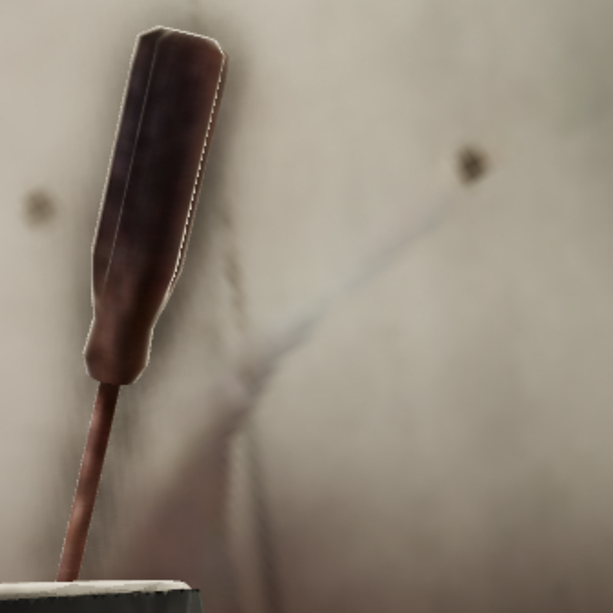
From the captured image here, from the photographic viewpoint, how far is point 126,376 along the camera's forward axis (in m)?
0.199

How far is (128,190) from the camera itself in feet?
0.621

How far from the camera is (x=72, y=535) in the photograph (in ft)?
0.678

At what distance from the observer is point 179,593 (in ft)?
0.287

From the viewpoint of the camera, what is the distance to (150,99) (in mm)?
186
